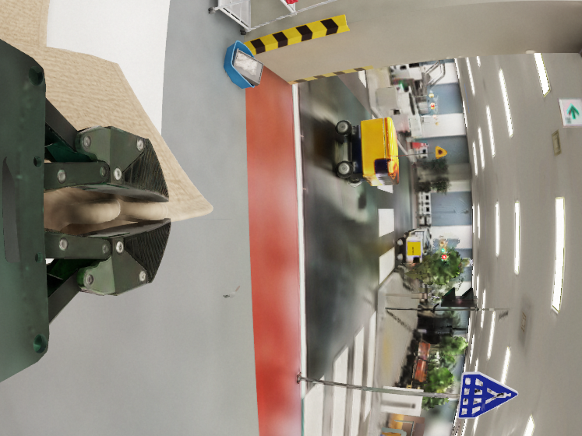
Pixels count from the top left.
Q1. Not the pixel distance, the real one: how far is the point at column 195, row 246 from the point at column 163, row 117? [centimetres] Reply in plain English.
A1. The distance separating the point at column 195, row 246 and the point at column 163, row 117 is roughly 72.0cm.

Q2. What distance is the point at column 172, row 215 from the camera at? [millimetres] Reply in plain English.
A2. From where the picture was taken, the point at column 172, row 215 is about 230mm away.

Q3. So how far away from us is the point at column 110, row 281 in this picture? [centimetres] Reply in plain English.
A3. The point at column 110, row 281 appears at a camera distance of 12.1cm.

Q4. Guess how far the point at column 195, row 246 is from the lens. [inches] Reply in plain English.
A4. The point at column 195, row 246 sits 71.1in from the camera.

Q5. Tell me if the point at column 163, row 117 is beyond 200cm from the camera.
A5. no

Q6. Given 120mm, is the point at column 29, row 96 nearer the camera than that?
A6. yes

